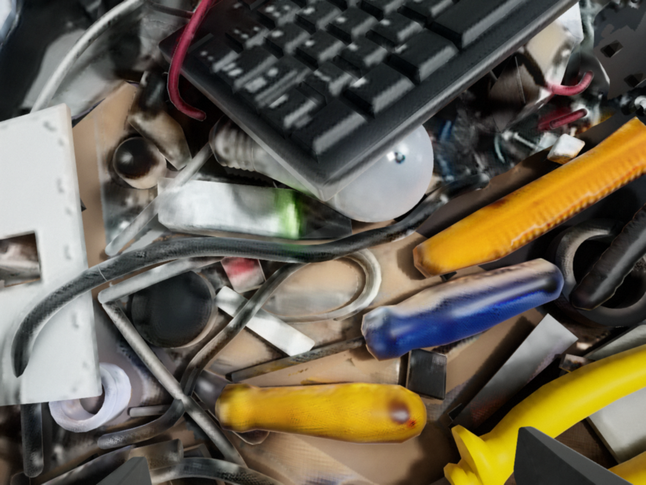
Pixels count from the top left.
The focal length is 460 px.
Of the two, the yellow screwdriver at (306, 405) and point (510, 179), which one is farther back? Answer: point (510, 179)
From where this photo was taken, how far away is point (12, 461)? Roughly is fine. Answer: 21 centimetres
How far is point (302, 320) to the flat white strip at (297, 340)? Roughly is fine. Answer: 1 centimetre
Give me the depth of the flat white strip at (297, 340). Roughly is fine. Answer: 21 centimetres
